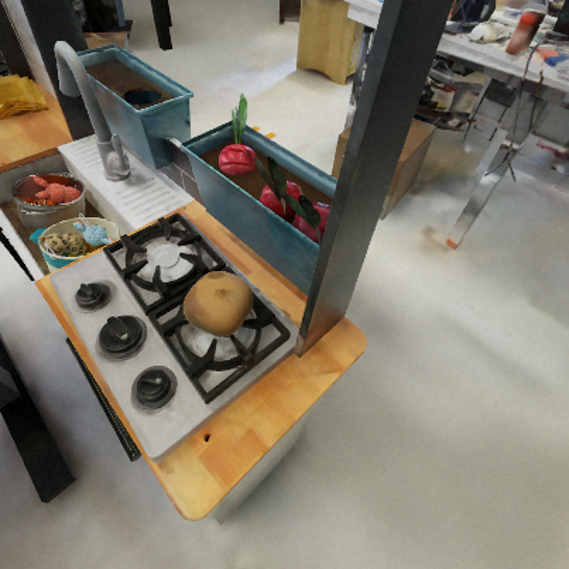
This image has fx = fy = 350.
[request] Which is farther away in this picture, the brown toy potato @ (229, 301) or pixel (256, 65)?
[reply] pixel (256, 65)
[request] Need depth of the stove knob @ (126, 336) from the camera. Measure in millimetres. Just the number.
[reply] 422
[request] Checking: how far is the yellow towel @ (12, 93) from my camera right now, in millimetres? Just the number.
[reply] 762
